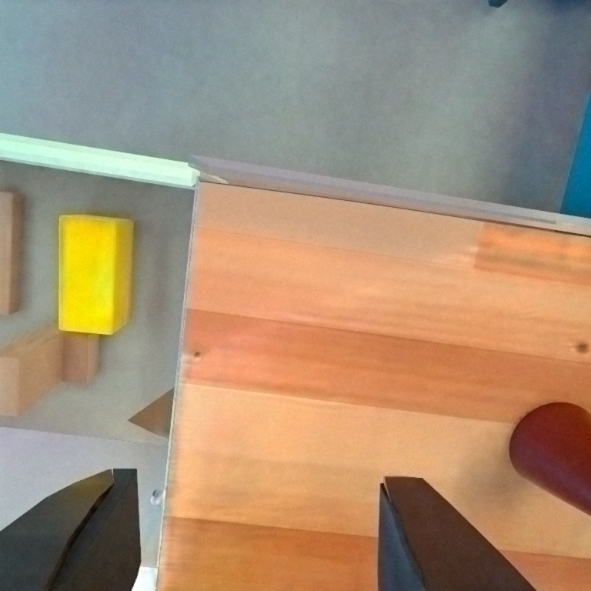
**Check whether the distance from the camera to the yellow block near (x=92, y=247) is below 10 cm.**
No.

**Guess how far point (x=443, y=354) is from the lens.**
~16.9 cm.

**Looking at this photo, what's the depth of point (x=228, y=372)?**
~16.7 cm.

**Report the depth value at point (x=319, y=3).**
~62.6 cm.

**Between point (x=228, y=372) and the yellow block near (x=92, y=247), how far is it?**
~10.7 cm.

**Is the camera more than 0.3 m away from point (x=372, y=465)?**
No.

